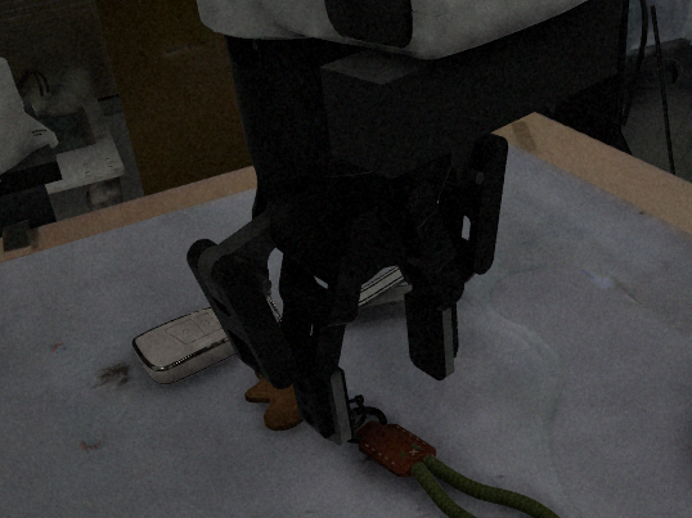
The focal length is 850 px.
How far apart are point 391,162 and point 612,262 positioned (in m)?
0.317

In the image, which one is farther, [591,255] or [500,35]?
[591,255]

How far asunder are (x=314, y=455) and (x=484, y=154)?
15.4 cm

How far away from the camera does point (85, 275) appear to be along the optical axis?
21.63 inches

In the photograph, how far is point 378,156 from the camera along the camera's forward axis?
21.5cm

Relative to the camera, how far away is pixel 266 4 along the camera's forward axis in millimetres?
237

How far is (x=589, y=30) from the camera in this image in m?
0.244

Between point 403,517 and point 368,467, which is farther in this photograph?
point 368,467

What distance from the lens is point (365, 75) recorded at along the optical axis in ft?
0.688

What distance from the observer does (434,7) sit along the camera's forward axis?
19.8 centimetres

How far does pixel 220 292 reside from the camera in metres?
0.282

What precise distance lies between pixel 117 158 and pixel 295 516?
1.888 m

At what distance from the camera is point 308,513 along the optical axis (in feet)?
1.156

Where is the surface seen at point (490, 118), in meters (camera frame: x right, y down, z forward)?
(0.039, -0.038, 0.231)

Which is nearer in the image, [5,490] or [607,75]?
[607,75]

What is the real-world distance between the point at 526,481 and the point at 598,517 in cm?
3.2

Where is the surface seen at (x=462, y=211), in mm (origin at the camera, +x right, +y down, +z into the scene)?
(48, -20, 352)

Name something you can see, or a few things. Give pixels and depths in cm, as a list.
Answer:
- white car key fob (182,345): 44.1 cm
- green cord keychain (396,441): 36.6 cm
